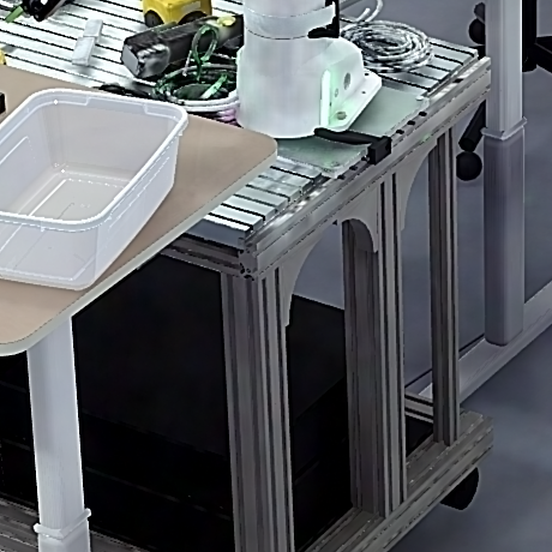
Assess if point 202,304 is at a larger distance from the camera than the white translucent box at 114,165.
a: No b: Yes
b
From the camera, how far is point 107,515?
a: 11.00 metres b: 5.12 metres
b
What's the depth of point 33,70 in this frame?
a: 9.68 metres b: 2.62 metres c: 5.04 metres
c
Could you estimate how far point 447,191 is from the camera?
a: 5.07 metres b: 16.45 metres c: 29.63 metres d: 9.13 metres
a
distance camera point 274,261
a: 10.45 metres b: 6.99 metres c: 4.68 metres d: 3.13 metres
c
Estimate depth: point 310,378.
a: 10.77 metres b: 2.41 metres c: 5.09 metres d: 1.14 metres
c
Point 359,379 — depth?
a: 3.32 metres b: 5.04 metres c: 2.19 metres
b
